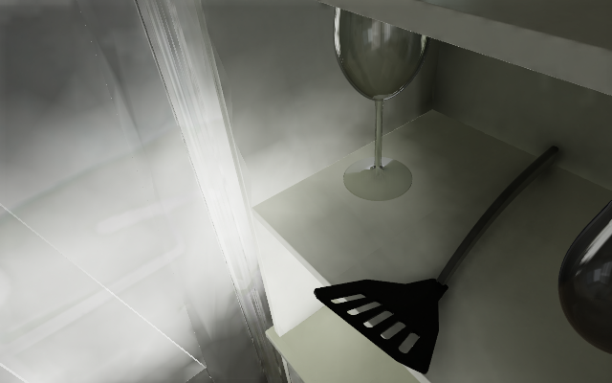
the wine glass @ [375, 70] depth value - 34.7 centimetres
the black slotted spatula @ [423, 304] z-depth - 31.4 centimetres
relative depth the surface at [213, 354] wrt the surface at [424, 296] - 55.5 centimetres
